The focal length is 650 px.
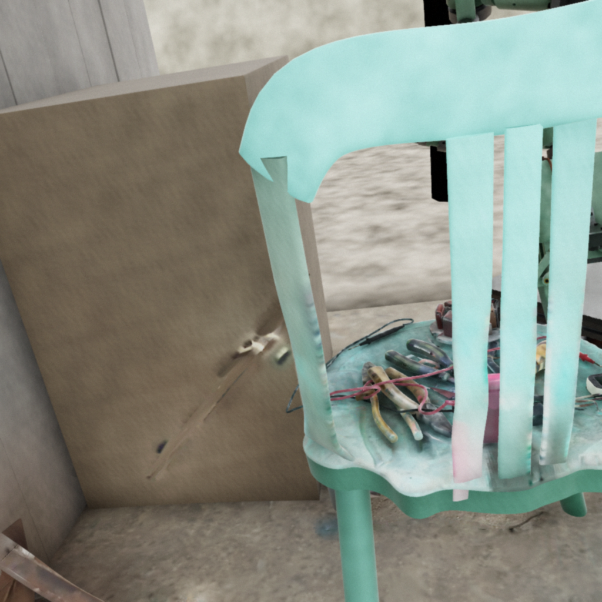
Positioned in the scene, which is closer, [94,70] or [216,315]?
[216,315]

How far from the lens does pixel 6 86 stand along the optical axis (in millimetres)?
1275

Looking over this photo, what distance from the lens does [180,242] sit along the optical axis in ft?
3.732

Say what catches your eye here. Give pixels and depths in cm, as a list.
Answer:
- pliers [390, 434]: 72.6 cm

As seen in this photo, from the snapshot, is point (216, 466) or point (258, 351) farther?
point (216, 466)

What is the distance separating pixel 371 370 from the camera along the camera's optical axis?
859 mm

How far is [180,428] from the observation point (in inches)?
51.10

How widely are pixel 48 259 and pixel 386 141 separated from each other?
0.847 metres

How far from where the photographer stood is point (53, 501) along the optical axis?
1.289 meters

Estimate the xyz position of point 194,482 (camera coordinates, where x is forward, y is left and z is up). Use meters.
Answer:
(1.348, 0.222, -0.380)

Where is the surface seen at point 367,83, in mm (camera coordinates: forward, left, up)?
(491, -51, 165)

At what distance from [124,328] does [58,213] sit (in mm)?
242

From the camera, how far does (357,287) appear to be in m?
2.359

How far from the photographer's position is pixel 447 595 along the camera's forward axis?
1.072 meters

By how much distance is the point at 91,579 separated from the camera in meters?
1.184

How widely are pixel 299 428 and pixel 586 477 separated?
0.663 metres

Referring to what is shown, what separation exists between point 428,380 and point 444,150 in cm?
42.8
